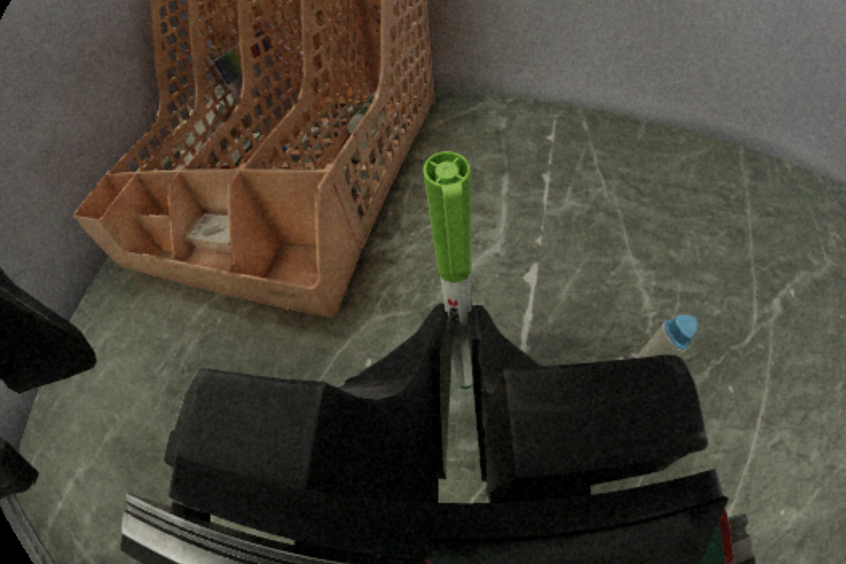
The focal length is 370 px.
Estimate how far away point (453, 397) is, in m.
0.225
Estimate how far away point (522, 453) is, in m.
0.030
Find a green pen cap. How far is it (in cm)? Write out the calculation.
Position in the image: (453, 222)
Opposite edges: (430, 217), (471, 216)
Apparent size = √((471 - 430)² + (217 - 216)²) = 41 px
Actual size ≈ 1.1 cm
Depth = focal length × actual size / apparent size = 370 × 1.1 / 41 = 9.9 cm
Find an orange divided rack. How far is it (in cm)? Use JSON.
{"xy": [300, 209], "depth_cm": 26.1}
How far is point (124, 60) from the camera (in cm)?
26.8
